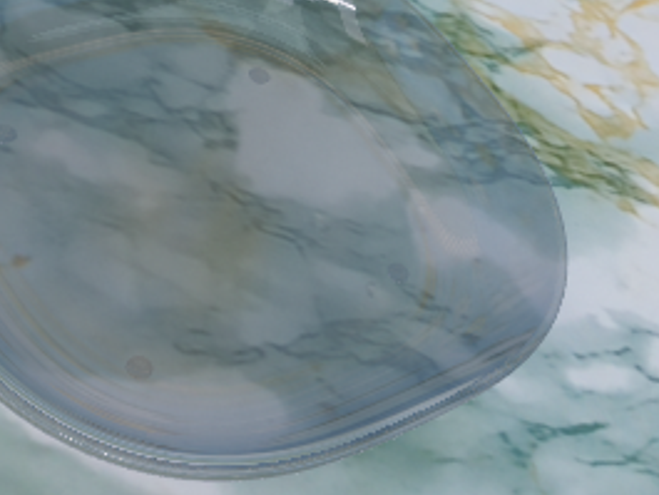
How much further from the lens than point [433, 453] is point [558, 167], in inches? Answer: 2.6 in
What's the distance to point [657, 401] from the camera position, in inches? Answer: 11.5 in
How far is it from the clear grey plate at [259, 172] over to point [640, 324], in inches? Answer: 3.8 in
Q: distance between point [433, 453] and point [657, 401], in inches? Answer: 2.4 in
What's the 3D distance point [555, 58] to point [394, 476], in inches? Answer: 5.9 in
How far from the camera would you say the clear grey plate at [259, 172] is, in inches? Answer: 11.5 in
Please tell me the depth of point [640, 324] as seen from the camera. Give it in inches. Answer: 12.1 in
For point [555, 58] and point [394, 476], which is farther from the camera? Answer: Point [555, 58]
